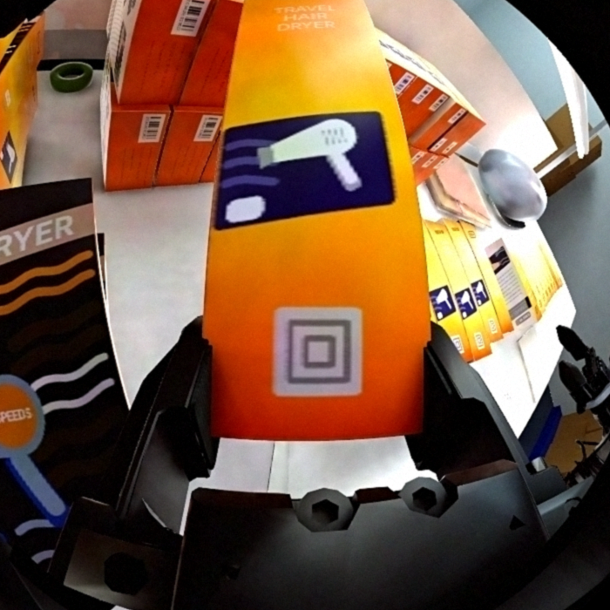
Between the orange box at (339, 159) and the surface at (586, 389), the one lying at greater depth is the surface at (586, 389).
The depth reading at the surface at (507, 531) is 0.02 m.
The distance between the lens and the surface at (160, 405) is 0.05 m.
